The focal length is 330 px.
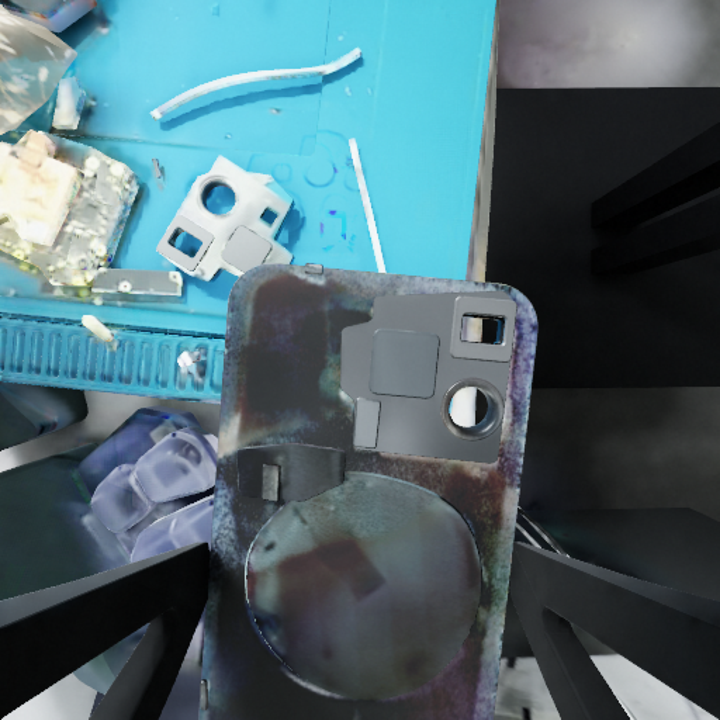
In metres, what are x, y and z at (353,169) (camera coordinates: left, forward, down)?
(0.002, 0.122, -0.071)

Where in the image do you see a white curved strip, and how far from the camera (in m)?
(357, 52), 0.119 m

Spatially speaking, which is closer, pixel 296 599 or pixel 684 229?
pixel 296 599

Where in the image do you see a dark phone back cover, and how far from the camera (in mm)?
[359,599], 83 mm

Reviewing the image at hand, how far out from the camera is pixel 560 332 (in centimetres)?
66.9

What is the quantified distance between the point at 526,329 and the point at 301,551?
0.08 metres

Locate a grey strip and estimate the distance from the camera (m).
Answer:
(103, 284), 0.117 m

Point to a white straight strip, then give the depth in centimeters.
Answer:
[359, 177], 11.9 centimeters

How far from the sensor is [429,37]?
12.1 centimetres

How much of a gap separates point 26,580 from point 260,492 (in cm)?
9.5

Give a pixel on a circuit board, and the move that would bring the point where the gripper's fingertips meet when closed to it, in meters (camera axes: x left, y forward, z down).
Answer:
[71, 193], offset (0.100, 0.030, -0.111)

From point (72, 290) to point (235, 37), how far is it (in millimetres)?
111

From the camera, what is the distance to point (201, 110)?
0.401 feet

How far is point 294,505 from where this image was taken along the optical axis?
0.268 feet

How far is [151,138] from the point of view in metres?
0.12

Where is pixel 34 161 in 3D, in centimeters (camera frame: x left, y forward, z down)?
(11.1, 11.1, -6.8)

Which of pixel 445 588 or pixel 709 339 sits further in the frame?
pixel 709 339

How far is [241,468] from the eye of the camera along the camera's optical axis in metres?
0.08

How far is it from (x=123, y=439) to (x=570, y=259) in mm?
782

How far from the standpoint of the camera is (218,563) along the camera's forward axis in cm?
8.3

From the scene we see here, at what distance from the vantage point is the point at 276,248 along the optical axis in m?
0.12

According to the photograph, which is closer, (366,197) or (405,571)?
(405,571)
